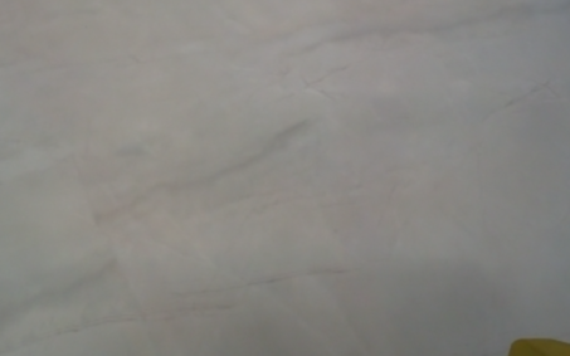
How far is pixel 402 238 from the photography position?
191mm

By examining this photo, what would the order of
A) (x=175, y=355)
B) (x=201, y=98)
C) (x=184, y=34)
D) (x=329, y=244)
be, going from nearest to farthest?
(x=175, y=355)
(x=329, y=244)
(x=201, y=98)
(x=184, y=34)

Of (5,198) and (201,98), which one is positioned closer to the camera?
(5,198)

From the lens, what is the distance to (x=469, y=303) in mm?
175

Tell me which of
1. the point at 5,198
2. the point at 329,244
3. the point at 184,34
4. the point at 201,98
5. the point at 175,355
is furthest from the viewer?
the point at 184,34

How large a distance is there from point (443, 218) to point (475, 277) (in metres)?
0.02

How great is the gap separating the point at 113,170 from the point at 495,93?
161 millimetres

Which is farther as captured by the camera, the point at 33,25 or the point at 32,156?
the point at 33,25

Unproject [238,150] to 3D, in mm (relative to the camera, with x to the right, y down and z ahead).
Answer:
(-19, -11, 220)

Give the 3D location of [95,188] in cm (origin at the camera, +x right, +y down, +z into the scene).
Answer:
(-7.6, 0.4, 21.2)

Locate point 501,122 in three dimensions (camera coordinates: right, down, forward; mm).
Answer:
(86, -22, 221)

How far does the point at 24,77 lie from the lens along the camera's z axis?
256 millimetres

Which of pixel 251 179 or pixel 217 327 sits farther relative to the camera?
pixel 251 179

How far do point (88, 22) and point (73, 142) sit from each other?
0.289ft

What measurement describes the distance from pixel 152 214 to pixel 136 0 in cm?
14.6

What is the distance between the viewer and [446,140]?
8.54 inches

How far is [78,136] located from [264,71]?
0.09 m

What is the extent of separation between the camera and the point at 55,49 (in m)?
0.27

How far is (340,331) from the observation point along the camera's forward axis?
6.76 inches

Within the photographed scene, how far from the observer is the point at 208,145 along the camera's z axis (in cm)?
22.2

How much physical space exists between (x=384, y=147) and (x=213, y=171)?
2.69 inches

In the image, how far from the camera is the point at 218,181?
0.21 m

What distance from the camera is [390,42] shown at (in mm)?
255
